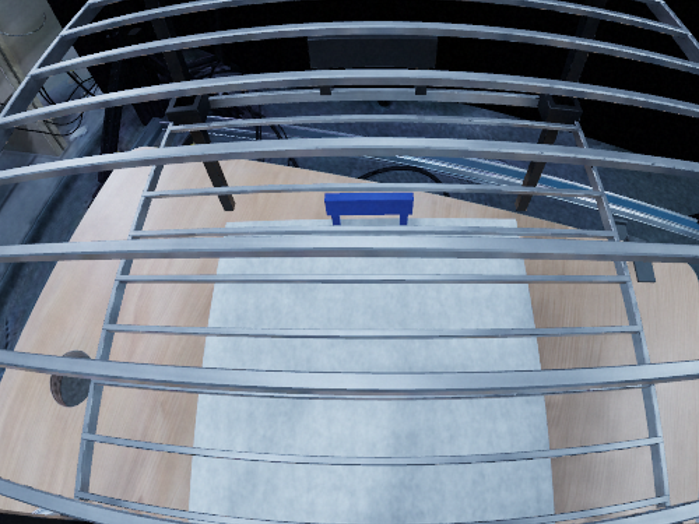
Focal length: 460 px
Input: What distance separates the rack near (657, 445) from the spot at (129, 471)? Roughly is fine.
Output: 13 in
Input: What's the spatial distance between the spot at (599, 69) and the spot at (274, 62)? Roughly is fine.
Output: 37 in
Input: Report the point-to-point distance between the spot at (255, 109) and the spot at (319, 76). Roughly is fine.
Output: 55 in
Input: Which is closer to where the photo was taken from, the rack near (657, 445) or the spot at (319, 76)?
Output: the spot at (319, 76)
